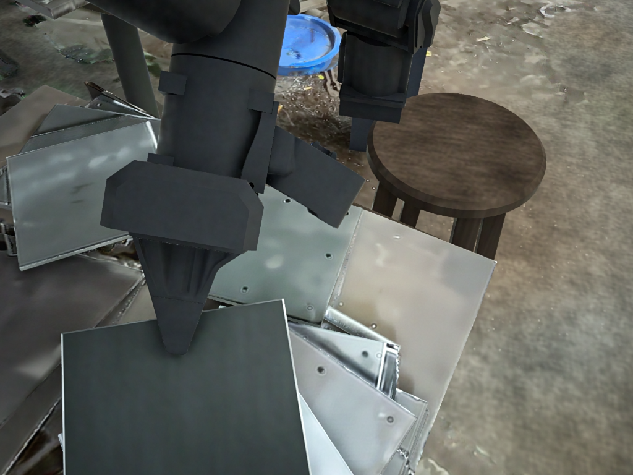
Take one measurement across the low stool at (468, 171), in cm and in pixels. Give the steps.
Physical size ≈ 25.7 cm
Edge pixels: (369, 129), (530, 197)
Apparent size = √((530 - 369)² + (197 - 129)²) = 175 px
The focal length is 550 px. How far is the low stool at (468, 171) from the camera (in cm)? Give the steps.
Distance = focal length · physical size / apparent size = 550 · 25.7 / 175 = 80.8 cm
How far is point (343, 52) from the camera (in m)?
0.509
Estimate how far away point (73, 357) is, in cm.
29.8
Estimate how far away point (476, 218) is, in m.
0.794
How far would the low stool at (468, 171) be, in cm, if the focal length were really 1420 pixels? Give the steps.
Distance = focal length · physical size / apparent size = 1420 · 25.7 / 175 = 208.5 cm
